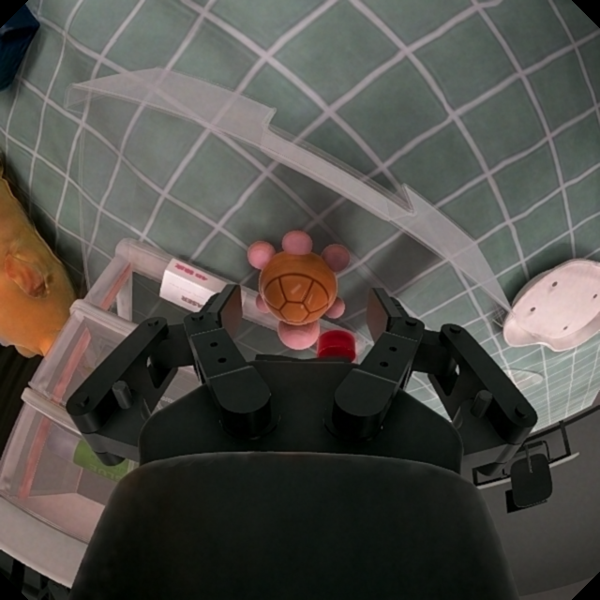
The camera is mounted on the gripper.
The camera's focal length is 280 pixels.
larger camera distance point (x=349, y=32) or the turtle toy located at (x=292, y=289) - The turtle toy located at (x=292, y=289).
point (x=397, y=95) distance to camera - 9.8 centimetres.
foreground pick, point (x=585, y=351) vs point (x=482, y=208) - Point (x=482, y=208).
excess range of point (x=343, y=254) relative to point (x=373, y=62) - 5.9 centimetres.
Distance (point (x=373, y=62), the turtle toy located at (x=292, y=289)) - 11.9 centimetres.
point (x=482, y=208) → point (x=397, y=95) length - 8.2 centimetres.
